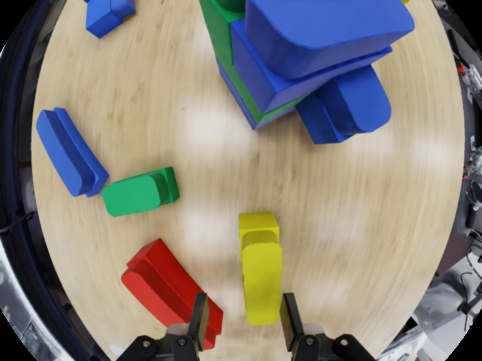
<question>What move do the gripper fingers need, in their own frame, to reach the yellow block located at (266, 256)? Reply in plain English.</question>
<answer>Should be 0.015 m to the right, 0.034 m up and 0.012 m forward.</answer>
<question>To grab the red block located at (149, 282), do I steer left or right? Reply in plain English.</question>
<answer>Pretty sure it's left.</answer>
<question>how much to nudge the hand left or right for the green block located at (139, 189)
Reply in plain English.</question>
<answer>Roughly 0.083 m to the left.</answer>
<question>How far up or down in the gripper frame must the TCP shift to be aligned with the blue long block located at (66, 141)? Reply in plain English.</question>
<answer>Nudge it 0.124 m up.</answer>
<question>With 0.07 m more along my pointing direction, would I still be short of the green block located at (139, 189)?</question>
<answer>no</answer>
<question>How much left-right adjustment before the fingers are lined up with the blue long block located at (66, 141)? Reply in plain English.</question>
<answer>That's 0.189 m to the left.</answer>
<question>Say the depth of the blue long block located at (66, 141). Reply in plain English.</question>
<answer>Around 0.136 m.</answer>
